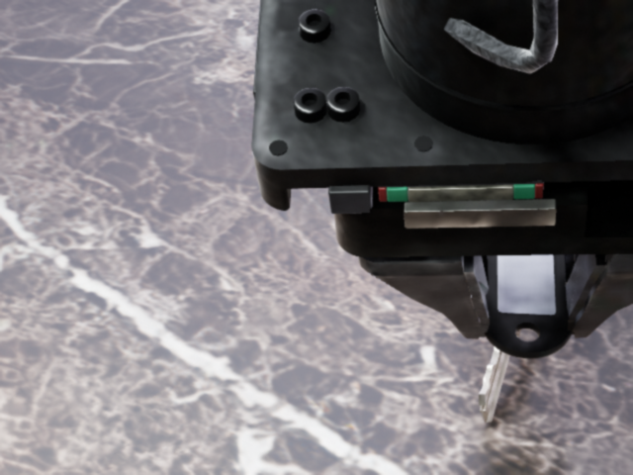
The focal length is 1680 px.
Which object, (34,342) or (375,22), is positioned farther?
(34,342)

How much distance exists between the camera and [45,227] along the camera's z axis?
48.4cm

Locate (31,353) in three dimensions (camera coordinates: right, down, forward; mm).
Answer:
(-74, 30, 436)

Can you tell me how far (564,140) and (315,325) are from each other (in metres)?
0.158

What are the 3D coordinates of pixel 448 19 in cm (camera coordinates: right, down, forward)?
(2.2, -3.6, 27.5)

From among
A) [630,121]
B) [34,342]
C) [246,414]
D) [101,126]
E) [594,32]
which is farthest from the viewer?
[101,126]

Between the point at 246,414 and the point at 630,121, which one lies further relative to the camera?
the point at 246,414

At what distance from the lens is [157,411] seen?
0.415 m

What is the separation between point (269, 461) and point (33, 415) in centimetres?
6.2

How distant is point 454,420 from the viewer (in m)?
0.408

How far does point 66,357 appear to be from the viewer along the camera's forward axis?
0.434 meters

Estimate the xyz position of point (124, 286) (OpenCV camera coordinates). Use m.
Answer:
(-0.053, 0.013, 0.459)

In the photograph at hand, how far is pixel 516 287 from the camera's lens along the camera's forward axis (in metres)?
0.394

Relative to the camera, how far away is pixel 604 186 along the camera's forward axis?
0.315 meters

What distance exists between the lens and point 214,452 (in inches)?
15.81

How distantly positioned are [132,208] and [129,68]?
86 millimetres

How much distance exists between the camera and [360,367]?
0.426m

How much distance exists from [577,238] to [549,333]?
0.078 m

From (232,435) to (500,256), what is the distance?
0.078 metres

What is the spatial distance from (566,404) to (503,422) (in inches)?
0.67

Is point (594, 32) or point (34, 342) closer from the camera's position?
point (594, 32)

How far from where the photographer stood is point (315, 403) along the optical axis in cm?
41.5

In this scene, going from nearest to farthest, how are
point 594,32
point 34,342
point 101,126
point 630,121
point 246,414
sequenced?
point 594,32 → point 630,121 → point 246,414 → point 34,342 → point 101,126
